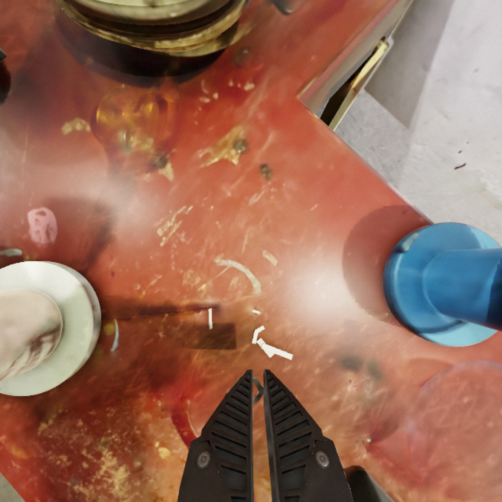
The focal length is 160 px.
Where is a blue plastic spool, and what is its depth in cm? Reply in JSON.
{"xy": [454, 278], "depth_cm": 14.5}
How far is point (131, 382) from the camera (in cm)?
17.4
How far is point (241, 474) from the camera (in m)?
0.067
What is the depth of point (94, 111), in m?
0.191
